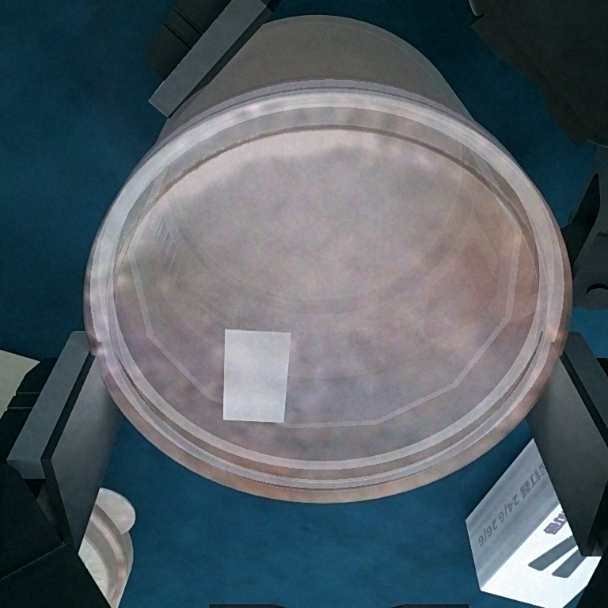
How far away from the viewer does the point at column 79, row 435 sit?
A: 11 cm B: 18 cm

A

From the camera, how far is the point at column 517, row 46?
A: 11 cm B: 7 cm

A

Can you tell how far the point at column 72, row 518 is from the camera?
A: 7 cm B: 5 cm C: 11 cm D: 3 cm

C

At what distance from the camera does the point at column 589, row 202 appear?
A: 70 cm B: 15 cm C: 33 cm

B

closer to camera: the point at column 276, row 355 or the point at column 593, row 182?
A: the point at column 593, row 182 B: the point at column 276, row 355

B

